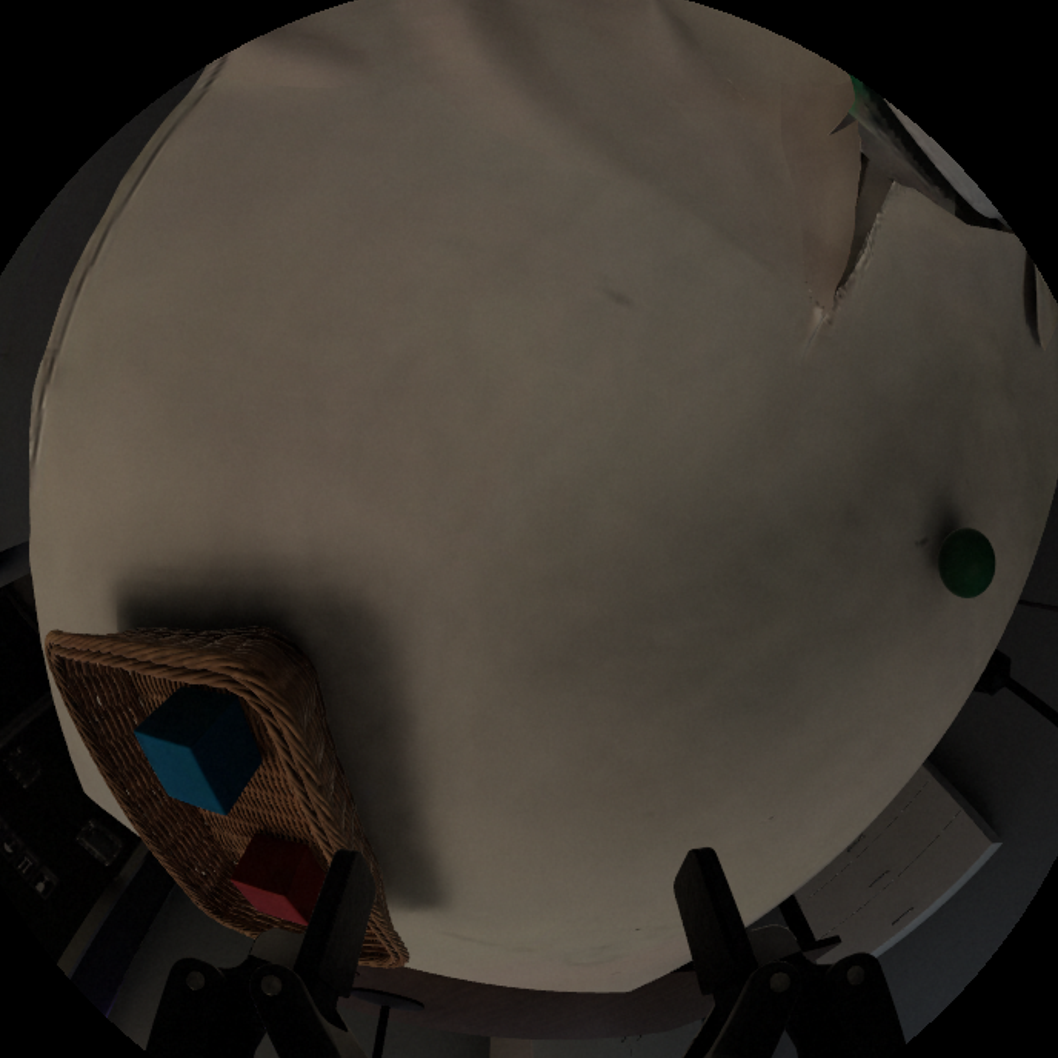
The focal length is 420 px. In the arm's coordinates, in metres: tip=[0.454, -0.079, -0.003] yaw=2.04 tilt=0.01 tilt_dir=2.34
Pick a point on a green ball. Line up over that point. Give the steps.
Green ball: pixel (966, 568)
Going straight down, the gripper lands at: (522, 670)
Gap right in the picture ≈ 0.258 m
Gap up in the picture ≈ 0.063 m
Picture right, in the arm's axes = (cos(yaw), sin(yaw)) = (cos(2.04), sin(2.04)) = (-0.452, 0.892)
Picture up, in the arm's axes = (-sin(yaw), cos(yaw)) = (-0.892, -0.452)
Move = gap right × picture right + gap up × picture up = 0.258 × (-0.452, 0.892) + 0.063 × (-0.892, -0.452) = (-0.173, 0.202) m
Target = tip + move = (0.454, -0.079) + (-0.173, 0.202) = (0.281, 0.123) m
Distance to move = √((-0.173)² + 0.202²) = 0.266 m
Lined up already (within 0.02 m)? 0.266 ≥ 0.02, so no
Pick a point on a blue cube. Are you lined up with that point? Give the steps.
Blue cube: pixel (174, 738)
Going straight down, the gripper lands at: (522, 670)
Gap right in the picture ≈ -0.172 m
Gap up in the picture ≈ -0.019 m
Picture right, in the arm's axes = (cos(yaw), sin(yaw)) = (cos(2.04), sin(2.04)) = (-0.452, 0.892)
Picture up, in the arm's axes = (-sin(yaw), cos(yaw)) = (-0.892, -0.452)
Move = gap right × picture right + gap up × picture up = -0.172 × (-0.452, 0.892) + (-0.019) × (-0.892, -0.452) = (0.095, -0.145) m
Target = tip + move = (0.454, -0.079) + (0.095, -0.145) = (0.549, -0.224) m
Distance to move = √(0.095² + (-0.145)²) = 0.173 m
Lined up (within 0.02 m)? 0.173 ≥ 0.02, so no
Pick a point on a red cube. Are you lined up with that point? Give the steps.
Red cube: pixel (268, 884)
Going straight down, the gripper lands at: (522, 670)
Gap right in the picture ≈ -0.171 m
Gap up in the picture ≈ -0.154 m
Picture right, in the arm's axes = (cos(yaw), sin(yaw)) = (cos(2.04), sin(2.04)) = (-0.452, 0.892)
Picture up, in the arm's axes = (-sin(yaw), cos(yaw)) = (-0.892, -0.452)
Move = gap right × picture right + gap up × picture up = -0.171 × (-0.452, 0.892) + (-0.154) × (-0.892, -0.452) = (0.215, -0.083) m
Target = tip + move = (0.454, -0.079) + (0.215, -0.083) = (0.669, -0.162) m
Distance to move = √(0.215² + (-0.083)²) = 0.230 m
Lined up (within 0.02 m)? 0.230 ≥ 0.02, so no
